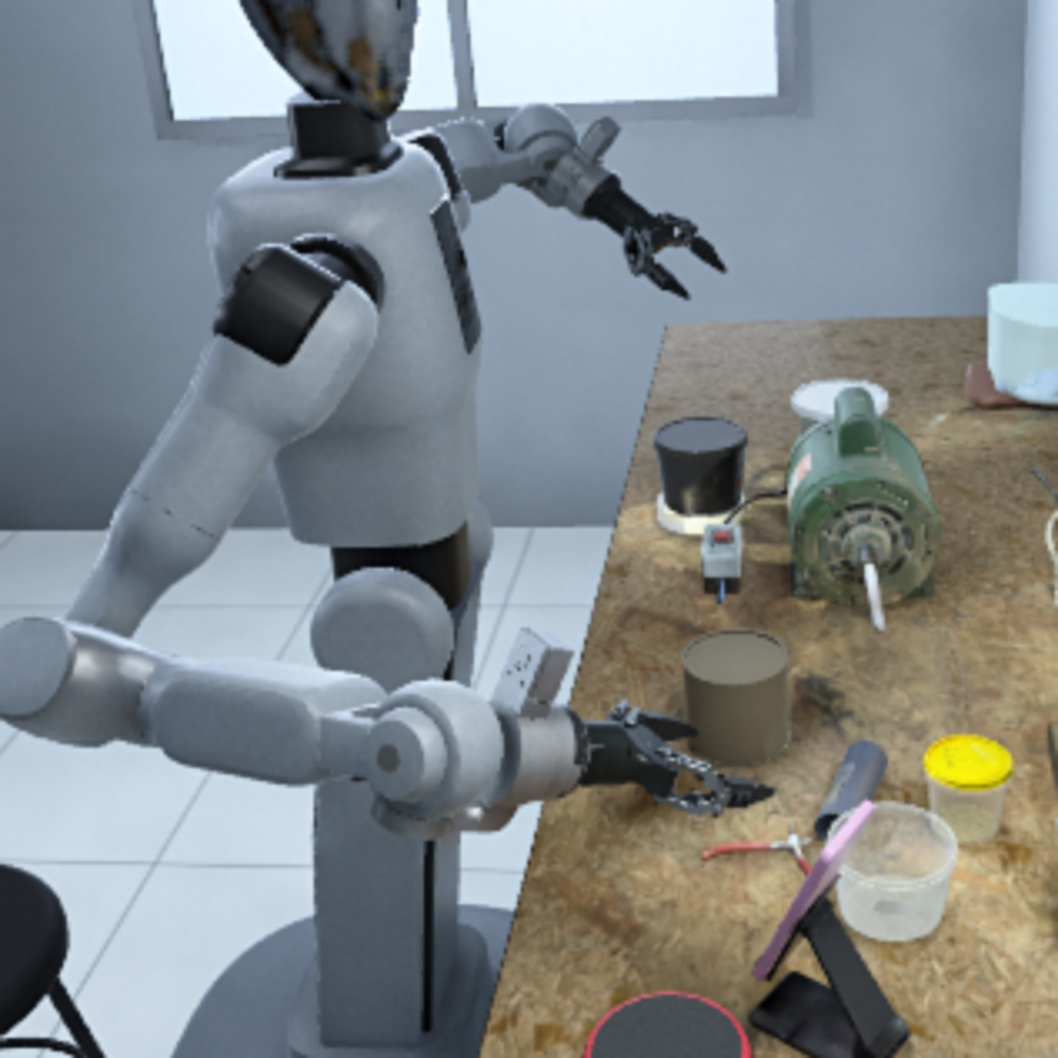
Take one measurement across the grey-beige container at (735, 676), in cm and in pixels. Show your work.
Actual size ≈ 14.0 cm
Edge pixels: (733, 627), (739, 767)
Apparent size = √((739 - 733)² + (767 - 627)²) = 140 px
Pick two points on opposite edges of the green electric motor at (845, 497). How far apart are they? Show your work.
Actual size ≈ 15.8 cm
Edge pixels: (788, 501), (927, 492)
Apparent size = √((927 - 788)² + (501 - 492)²) = 139 px
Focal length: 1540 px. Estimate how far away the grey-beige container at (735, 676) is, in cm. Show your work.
Distance = focal length × actual size / apparent size = 1540 × 14.0 / 140 = 154.0 cm
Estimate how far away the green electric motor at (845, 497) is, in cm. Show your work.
Distance = focal length × actual size / apparent size = 1540 × 15.8 / 139 = 175.1 cm
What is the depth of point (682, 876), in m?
1.365
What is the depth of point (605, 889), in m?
1.355
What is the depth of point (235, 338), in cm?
127.1
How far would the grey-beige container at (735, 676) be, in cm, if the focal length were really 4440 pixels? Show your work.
Distance = focal length × actual size / apparent size = 4440 × 14.0 / 140 = 444.0 cm
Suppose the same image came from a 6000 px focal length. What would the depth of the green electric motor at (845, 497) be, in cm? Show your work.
Distance = focal length × actual size / apparent size = 6000 × 15.8 / 139 = 682.0 cm
